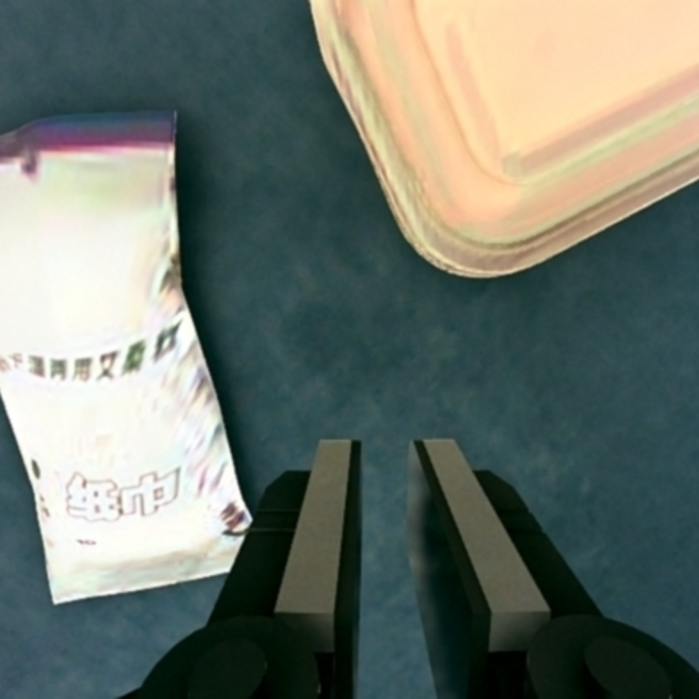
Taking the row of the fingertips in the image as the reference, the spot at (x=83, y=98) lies above it.
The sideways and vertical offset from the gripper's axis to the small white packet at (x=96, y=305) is 0.110 m to the left and 0.018 m up.
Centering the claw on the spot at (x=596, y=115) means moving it 0.073 m to the right and 0.082 m up.
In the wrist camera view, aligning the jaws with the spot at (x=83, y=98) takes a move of 0.122 m to the left and 0.102 m up.
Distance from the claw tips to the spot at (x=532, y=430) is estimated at 0.201 m.
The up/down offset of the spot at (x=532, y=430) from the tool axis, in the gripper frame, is 0.060 m down.
